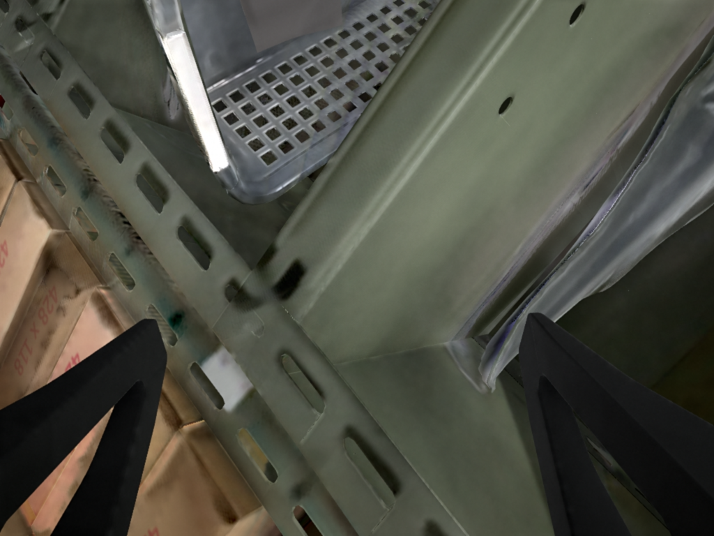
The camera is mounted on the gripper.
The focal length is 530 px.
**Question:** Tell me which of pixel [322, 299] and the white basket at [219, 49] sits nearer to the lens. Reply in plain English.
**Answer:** Pixel [322, 299] is closer to the camera.

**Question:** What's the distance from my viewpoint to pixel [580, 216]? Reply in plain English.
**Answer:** Estimated at 17.7in.

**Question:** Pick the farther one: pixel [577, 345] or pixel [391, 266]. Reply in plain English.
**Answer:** Pixel [391, 266] is farther.

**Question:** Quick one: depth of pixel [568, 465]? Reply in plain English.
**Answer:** Around 4.3in.

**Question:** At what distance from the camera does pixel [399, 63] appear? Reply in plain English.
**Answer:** Pixel [399, 63] sits about 7.6in away.

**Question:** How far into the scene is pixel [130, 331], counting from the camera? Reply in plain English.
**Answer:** 4.7in or so.

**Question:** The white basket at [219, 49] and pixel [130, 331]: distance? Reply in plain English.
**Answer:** Approximately 13.3in.

